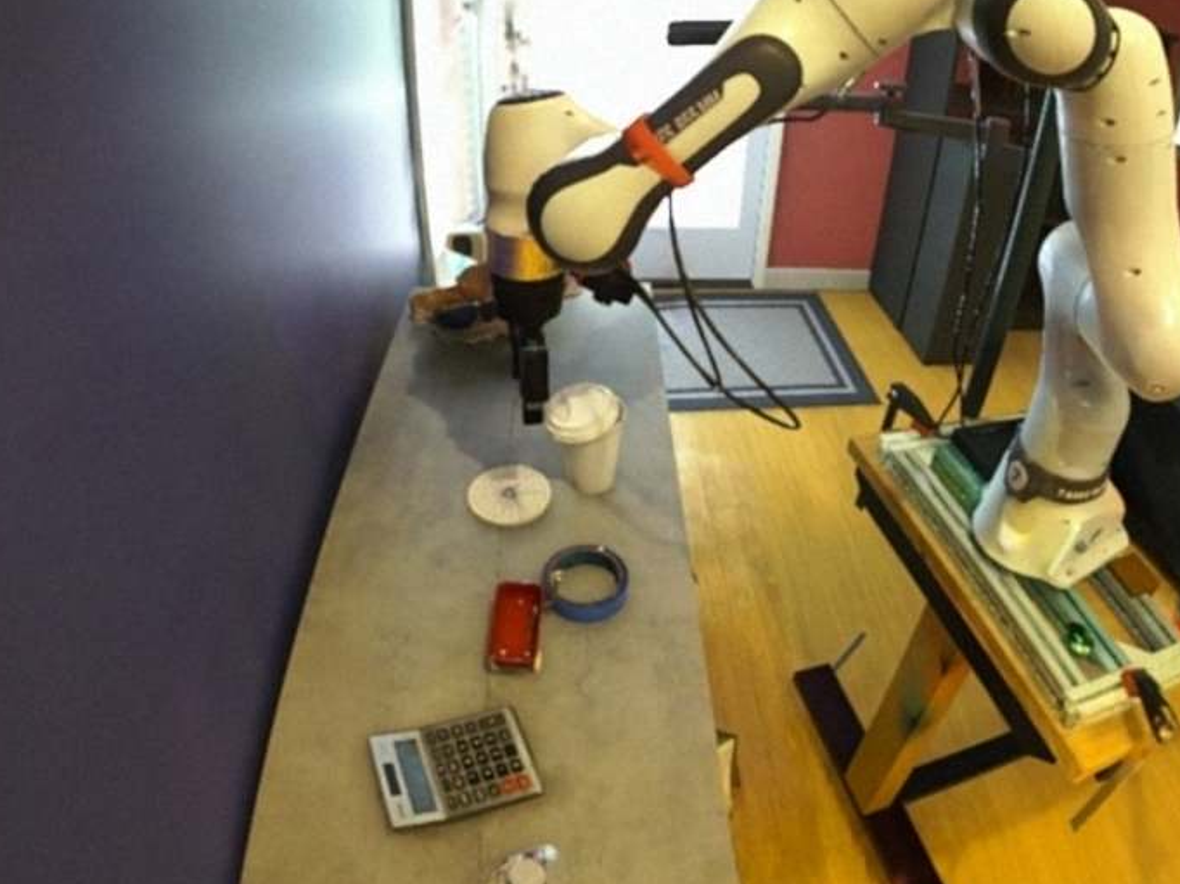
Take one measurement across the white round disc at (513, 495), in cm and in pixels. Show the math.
Real size ≈ 10.4 cm
Opposite edges: (467, 495), (549, 495)
Size in pixels = 549 - 467 = 82 px
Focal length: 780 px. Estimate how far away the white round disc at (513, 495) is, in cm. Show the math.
Depth = focal length * real size / size in pixels = 780 * 10.4 / 82 = 98.9 cm
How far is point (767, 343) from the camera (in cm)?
269.7
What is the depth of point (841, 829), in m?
1.352
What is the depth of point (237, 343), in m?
0.689
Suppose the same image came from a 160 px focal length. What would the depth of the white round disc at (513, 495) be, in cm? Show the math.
Depth = focal length * real size / size in pixels = 160 * 10.4 / 82 = 20.3 cm
